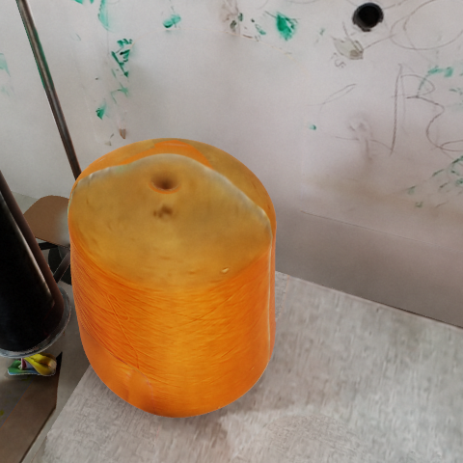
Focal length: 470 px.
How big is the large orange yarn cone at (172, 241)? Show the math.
Actual size ≈ 19.6 cm
Opposite edges: (172, 138), (172, 417)
Size in pixels = 417 - 138 = 279 px
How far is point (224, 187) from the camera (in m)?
0.28
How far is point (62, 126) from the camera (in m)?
0.39
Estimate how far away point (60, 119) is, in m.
0.38
